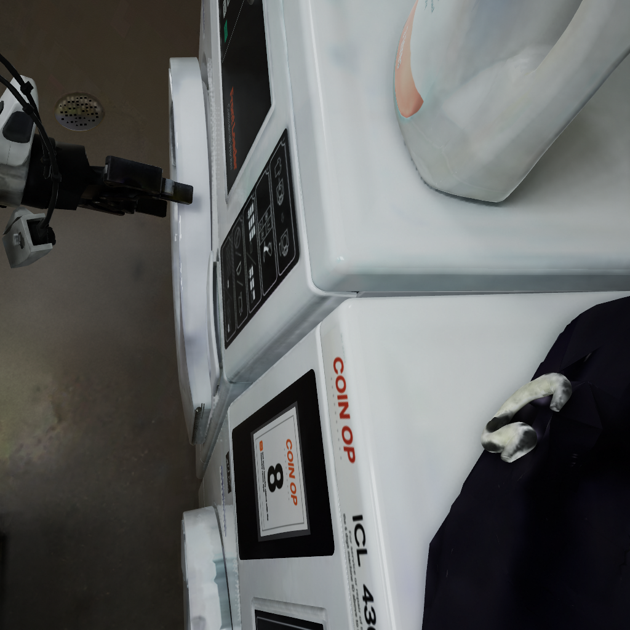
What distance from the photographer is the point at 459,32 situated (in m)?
0.30

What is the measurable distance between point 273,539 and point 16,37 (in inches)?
69.83

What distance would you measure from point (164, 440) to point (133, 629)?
38.9 cm

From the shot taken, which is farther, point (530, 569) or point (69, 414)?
point (69, 414)

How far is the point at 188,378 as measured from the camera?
71.9 cm

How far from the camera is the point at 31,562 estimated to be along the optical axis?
1223 millimetres

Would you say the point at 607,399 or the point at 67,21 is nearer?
the point at 607,399

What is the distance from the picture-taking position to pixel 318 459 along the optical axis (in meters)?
0.35

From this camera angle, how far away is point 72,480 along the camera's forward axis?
1295mm

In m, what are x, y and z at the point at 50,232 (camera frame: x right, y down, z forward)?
(-0.268, -0.084, 0.599)

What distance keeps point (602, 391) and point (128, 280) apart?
1.35 metres

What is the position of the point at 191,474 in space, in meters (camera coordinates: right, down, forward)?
(-0.284, 0.366, 1.353)

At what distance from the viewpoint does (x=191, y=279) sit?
2.355ft

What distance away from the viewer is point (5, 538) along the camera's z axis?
1228 mm

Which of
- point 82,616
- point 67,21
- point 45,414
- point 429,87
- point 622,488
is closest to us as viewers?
point 622,488

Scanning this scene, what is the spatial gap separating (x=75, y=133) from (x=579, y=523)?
165.3cm

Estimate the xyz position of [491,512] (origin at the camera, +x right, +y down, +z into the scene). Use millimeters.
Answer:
(84, 94, 281)

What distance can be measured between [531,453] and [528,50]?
0.20m

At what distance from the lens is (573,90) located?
0.27 m

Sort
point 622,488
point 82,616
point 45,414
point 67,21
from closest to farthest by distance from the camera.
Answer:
point 622,488 < point 82,616 < point 45,414 < point 67,21

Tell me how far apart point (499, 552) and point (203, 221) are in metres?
0.54

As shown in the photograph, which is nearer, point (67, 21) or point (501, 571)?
point (501, 571)

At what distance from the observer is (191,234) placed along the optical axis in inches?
28.13
